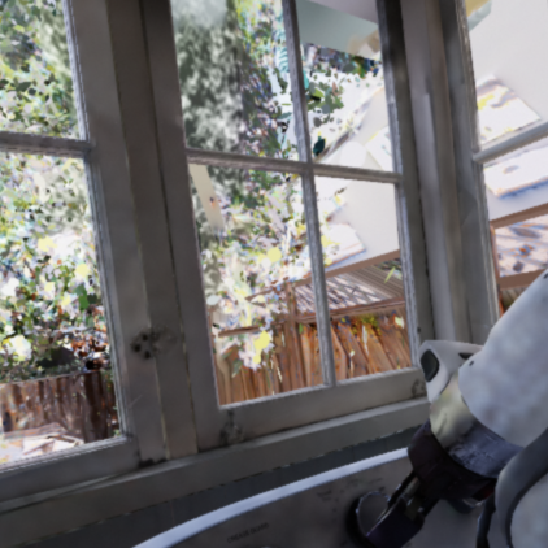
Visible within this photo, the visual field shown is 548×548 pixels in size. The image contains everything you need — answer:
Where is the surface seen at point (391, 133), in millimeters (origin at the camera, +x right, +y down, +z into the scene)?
(258, -294, 1092)

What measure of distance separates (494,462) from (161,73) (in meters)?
0.738

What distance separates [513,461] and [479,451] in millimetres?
106

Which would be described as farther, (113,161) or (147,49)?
(147,49)

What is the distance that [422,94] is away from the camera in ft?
3.558

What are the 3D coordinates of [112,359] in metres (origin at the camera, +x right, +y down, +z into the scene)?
(-0.238, 0.131, 0.700)

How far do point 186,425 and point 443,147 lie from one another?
0.781 m

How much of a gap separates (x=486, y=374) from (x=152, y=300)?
20.97 inches

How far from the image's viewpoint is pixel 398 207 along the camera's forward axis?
3.511 feet

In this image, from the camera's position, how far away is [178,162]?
31.59 inches

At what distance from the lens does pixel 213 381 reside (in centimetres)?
76.2

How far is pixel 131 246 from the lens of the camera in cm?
73.9

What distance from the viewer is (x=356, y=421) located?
0.828m

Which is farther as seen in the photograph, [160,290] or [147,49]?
[147,49]

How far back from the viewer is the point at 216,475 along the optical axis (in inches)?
26.71

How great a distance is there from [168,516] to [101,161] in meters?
0.520

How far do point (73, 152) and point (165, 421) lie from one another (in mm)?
413

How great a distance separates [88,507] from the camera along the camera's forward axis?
0.587 m

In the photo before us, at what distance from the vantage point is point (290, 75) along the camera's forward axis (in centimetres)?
97.4

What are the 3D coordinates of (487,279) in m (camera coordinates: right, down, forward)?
(0.453, 0.020, 1.000)
